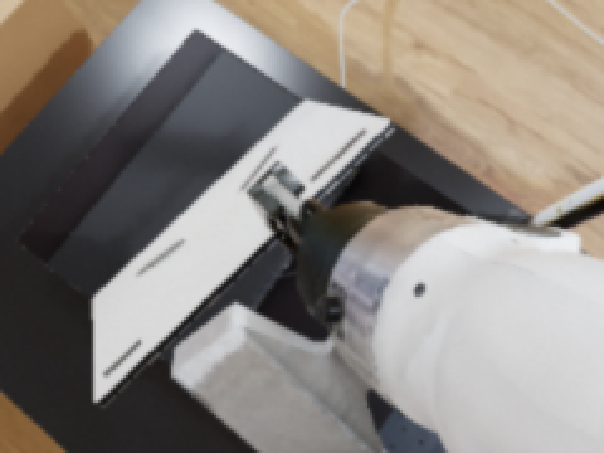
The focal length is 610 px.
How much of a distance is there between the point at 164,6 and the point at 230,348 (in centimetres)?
76.4

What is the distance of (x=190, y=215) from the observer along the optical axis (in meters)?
0.609

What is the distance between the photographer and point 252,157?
611mm

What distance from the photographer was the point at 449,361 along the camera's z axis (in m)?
0.196

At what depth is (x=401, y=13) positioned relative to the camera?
1697 mm

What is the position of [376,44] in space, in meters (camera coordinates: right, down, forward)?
(0.204, -0.514, 1.681)

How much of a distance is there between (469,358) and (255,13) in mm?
1663

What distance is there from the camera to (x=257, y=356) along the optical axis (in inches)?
10.61

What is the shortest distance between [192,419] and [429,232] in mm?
621

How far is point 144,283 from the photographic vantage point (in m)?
0.553

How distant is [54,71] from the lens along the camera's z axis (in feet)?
4.388

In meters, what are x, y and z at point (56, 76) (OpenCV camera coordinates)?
(-0.557, -0.343, 1.356)

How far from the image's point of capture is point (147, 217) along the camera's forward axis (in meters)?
0.724

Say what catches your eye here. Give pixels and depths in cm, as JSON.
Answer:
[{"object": "thin white board", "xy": [122, 318], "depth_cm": 52.7}]
